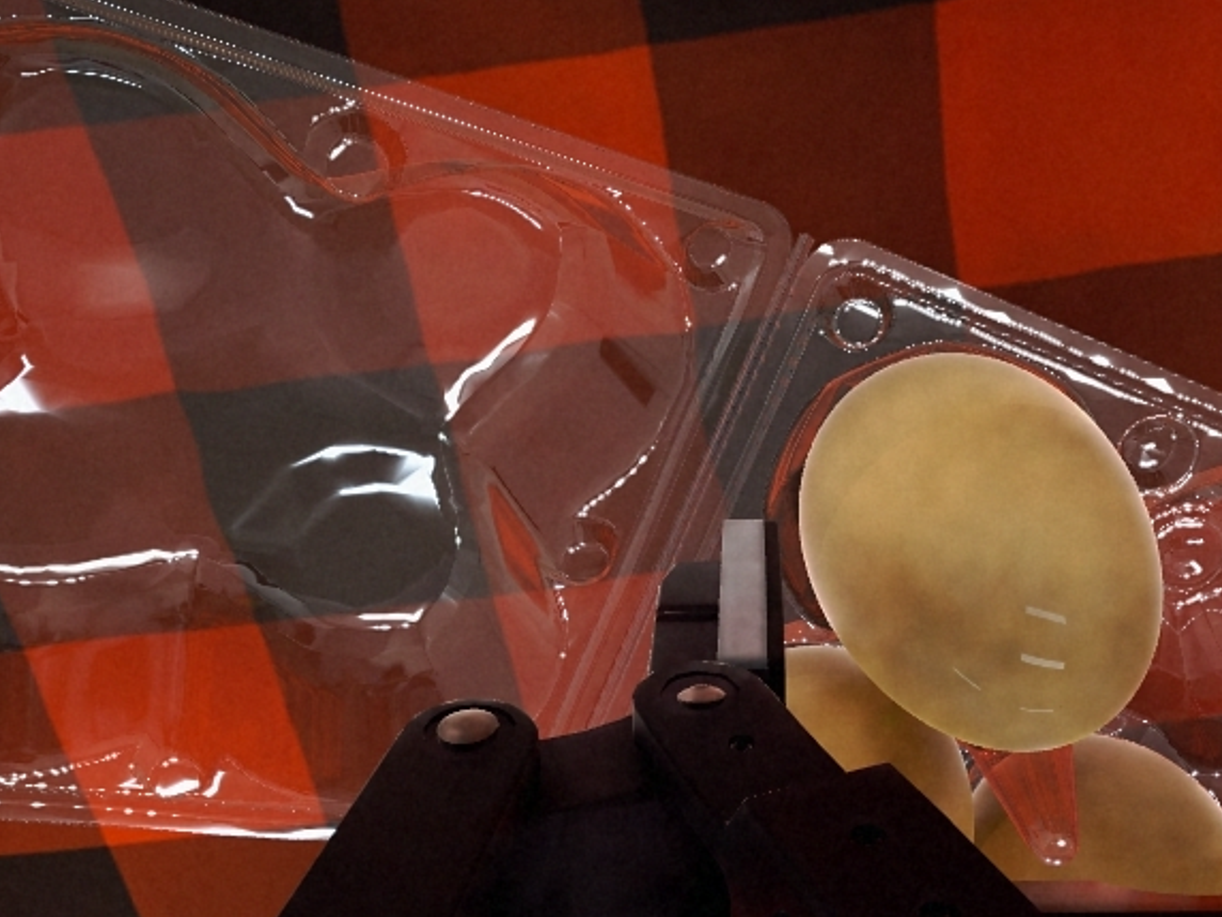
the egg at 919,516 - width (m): 0.042
